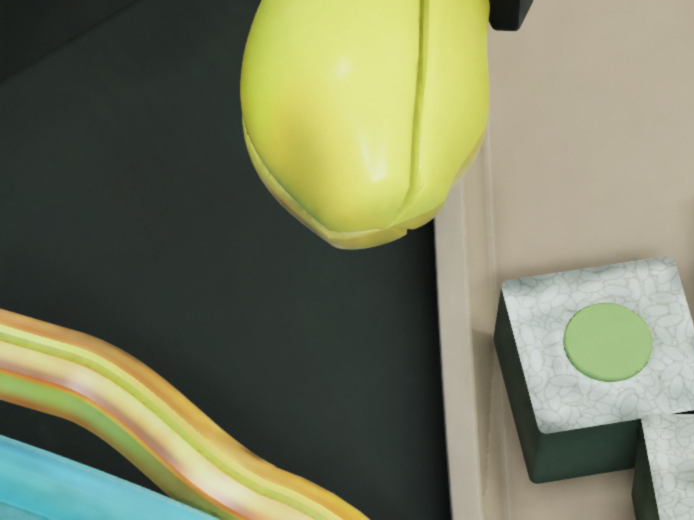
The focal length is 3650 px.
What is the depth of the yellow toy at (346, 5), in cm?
52.4
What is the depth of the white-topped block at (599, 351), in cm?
76.2
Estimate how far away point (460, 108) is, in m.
0.493
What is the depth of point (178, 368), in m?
0.766
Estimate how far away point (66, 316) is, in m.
0.771
